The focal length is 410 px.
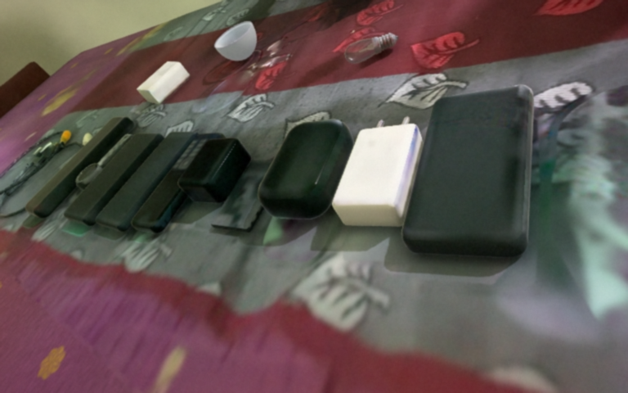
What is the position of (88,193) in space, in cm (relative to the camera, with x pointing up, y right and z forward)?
(0.3, -26.2, 47.3)

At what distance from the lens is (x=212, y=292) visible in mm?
297

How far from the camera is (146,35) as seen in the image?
94.0 cm

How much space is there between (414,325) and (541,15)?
28.6 cm

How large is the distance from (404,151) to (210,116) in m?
0.30

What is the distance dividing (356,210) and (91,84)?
2.721ft

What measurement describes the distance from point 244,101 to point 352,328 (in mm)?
336

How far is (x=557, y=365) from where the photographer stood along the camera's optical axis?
0.564 feet

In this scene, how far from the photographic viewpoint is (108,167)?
1.631ft

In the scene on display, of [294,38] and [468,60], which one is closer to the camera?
[468,60]

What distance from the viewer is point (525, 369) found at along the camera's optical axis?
0.18 m

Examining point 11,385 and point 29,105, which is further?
point 29,105

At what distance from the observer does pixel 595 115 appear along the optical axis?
0.24m

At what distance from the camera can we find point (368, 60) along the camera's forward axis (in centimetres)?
41.7

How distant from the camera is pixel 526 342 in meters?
0.18

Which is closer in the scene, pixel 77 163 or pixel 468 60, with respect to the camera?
pixel 468 60

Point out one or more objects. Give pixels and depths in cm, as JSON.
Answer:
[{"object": "white hollow hemisphere", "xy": [235, 43], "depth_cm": 52.7}, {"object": "black glossy case", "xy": [288, 180], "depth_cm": 29.1}, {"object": "small black adapter", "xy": [227, 167], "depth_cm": 36.0}, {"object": "black power bank", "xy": [450, 205], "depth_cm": 22.9}]

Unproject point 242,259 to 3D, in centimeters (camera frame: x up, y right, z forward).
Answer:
(-4.7, -5.4, 30.5)
